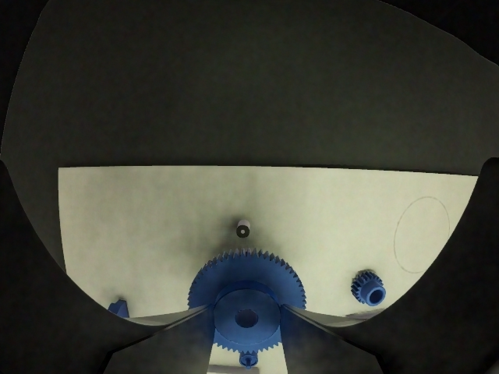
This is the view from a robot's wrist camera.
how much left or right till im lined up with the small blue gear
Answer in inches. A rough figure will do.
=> right: 3 in
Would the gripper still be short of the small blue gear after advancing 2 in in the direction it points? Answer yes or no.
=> no
